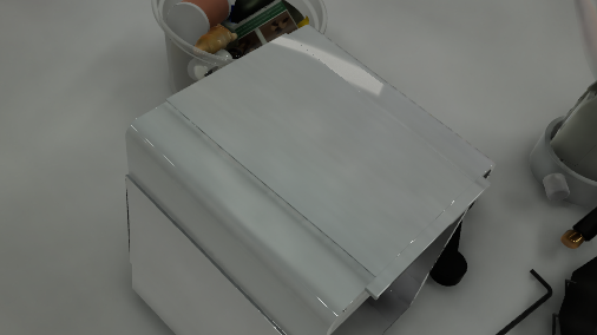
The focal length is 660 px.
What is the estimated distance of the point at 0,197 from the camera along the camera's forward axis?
0.395 metres

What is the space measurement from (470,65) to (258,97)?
313mm

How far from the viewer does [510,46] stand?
0.575m

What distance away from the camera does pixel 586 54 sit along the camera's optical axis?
1.920 ft

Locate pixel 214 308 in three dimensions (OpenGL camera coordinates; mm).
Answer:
(-38, -63, -296)

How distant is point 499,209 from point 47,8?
1.208ft

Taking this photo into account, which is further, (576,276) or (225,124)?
(576,276)

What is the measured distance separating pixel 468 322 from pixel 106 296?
0.212 metres

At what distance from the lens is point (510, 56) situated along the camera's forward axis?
0.566 meters

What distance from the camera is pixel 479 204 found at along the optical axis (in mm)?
454

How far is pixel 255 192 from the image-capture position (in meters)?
0.256

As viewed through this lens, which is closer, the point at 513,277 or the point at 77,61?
the point at 513,277

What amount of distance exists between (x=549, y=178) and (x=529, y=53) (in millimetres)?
174

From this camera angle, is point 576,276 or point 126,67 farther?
point 126,67

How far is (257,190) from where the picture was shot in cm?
25.7

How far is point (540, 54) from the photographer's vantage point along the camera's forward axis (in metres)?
0.575

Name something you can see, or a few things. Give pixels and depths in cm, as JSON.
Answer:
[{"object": "hex key", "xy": [498, 334], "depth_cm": 38.8}]

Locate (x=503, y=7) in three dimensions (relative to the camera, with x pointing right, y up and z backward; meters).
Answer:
(0.192, 0.150, -0.611)
